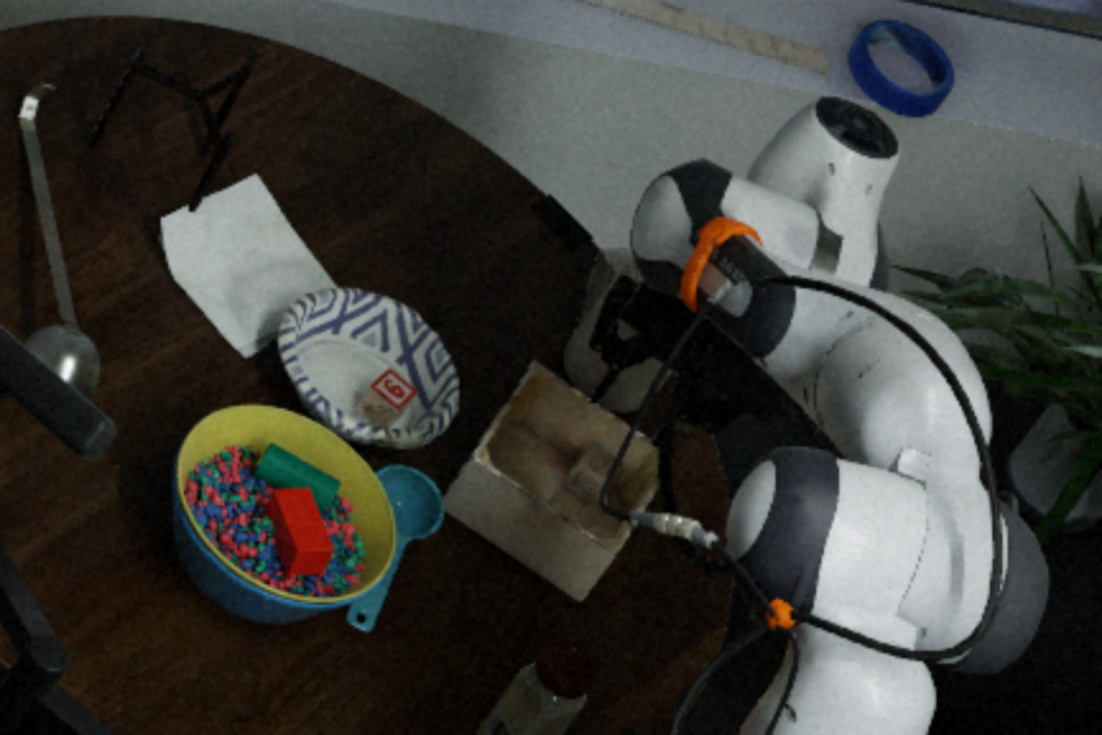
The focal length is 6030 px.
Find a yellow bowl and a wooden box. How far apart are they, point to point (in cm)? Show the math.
Yellow bowl: pixel (292, 432), depth: about 445.7 cm
Wooden box: pixel (521, 465), depth: about 462.2 cm
Gap in the image plane: about 17.9 cm
Depth gap = 462.2 - 445.7 = 16.5 cm
Distance = sqrt(gap in the image plane^2 + depth gap^2) = sqrt(17.9^2 + 16.5^2) = 24.3 cm
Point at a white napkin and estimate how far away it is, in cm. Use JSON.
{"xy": [225, 279], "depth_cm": 461.5}
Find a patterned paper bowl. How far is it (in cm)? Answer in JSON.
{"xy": [330, 353], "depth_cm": 461.9}
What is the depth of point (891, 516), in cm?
391.8
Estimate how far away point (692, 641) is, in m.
4.584
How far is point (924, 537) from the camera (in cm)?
392.5
